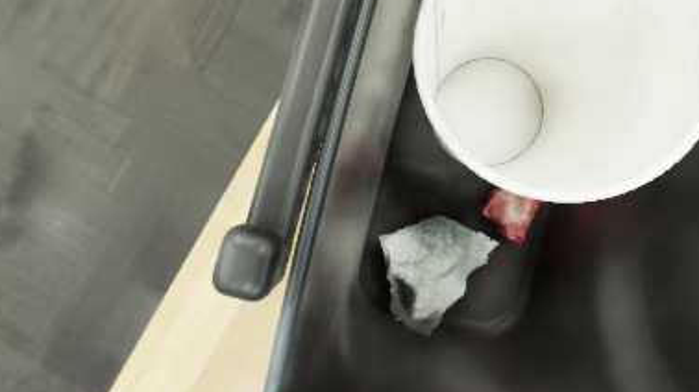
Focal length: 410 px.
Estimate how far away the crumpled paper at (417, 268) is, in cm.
20.5
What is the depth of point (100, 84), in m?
0.962
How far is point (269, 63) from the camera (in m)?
0.963
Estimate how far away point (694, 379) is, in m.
0.123
